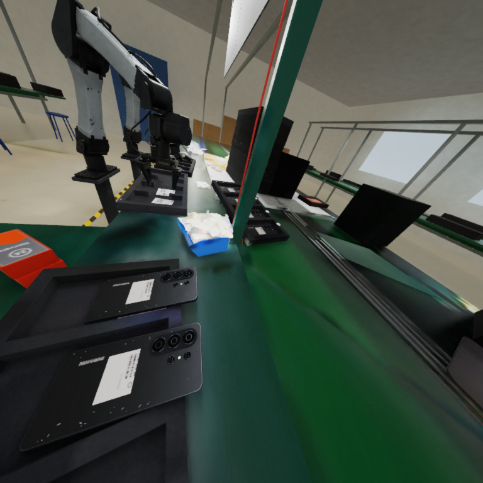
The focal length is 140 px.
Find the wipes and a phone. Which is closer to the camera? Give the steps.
Wipes: pixel (205, 224), depth ≈ 42.8 cm
Phone: pixel (120, 377), depth ≈ 17.3 cm
Comparison: 17.3 < 42.8
Answer: phone
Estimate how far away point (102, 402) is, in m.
0.157
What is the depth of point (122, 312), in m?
0.230
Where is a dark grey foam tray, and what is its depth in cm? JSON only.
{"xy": [130, 199], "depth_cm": 52.6}
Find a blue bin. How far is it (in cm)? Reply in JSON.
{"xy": [222, 244], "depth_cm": 42.4}
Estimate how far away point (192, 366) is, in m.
0.186
